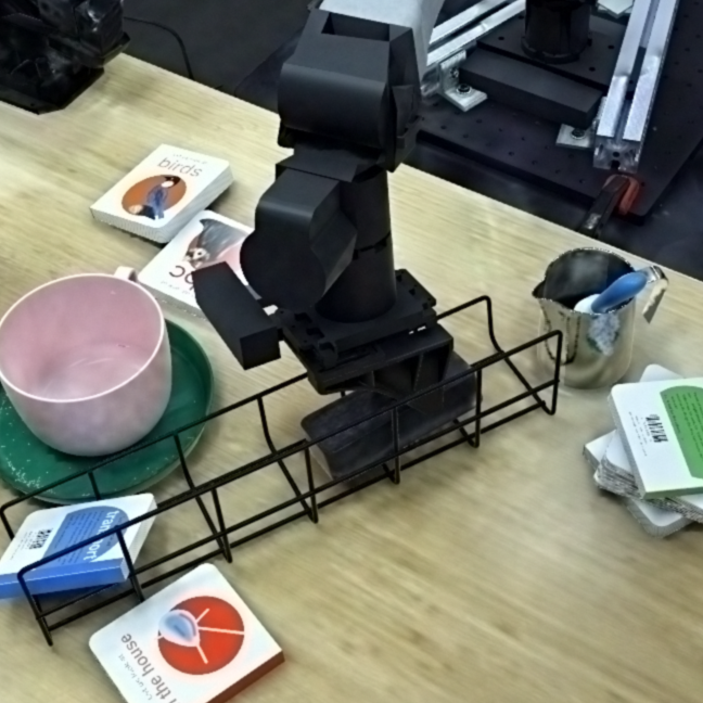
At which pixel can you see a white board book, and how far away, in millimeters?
(214, 656), 887 millimeters

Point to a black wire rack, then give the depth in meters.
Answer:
(394, 406), 0.893 meters

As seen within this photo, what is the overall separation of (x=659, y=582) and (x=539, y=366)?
0.681 ft

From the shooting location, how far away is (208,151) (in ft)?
4.086

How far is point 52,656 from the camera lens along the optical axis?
911mm

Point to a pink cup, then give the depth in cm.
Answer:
(80, 327), 105.2 cm

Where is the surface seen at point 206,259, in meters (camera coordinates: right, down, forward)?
(-0.123, -0.078, 1.133)

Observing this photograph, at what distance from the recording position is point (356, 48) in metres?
0.799

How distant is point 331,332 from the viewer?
87.9 centimetres

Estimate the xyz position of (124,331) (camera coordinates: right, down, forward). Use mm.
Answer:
(-179, -16, 1054)

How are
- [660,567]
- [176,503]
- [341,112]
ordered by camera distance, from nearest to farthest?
1. [341,112]
2. [176,503]
3. [660,567]

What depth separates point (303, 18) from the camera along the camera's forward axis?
2648 mm

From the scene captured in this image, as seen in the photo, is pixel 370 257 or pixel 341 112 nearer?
pixel 341 112

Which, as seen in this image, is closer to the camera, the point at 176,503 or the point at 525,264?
the point at 176,503

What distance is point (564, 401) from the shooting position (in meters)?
1.025

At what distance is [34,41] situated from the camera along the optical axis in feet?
4.219

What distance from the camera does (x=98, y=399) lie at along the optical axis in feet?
3.083

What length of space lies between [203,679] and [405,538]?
0.575 feet

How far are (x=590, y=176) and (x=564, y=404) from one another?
0.983 ft

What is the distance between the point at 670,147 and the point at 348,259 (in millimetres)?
547
